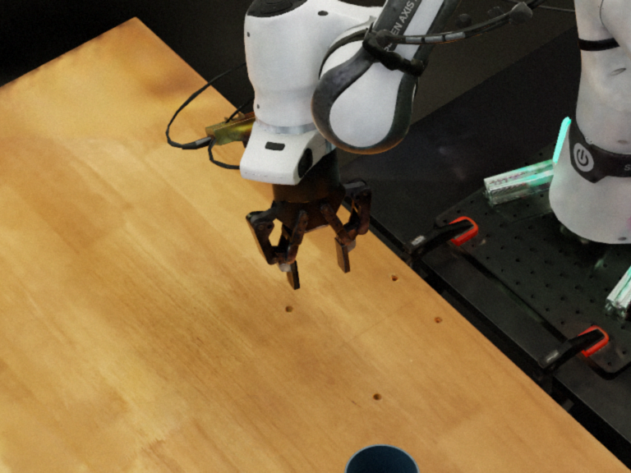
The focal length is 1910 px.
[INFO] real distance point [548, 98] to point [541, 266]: 1 foot
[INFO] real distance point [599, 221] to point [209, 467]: 2 feet
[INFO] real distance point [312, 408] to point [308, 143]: 1 foot
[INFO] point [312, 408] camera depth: 7 feet
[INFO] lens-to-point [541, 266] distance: 8 feet
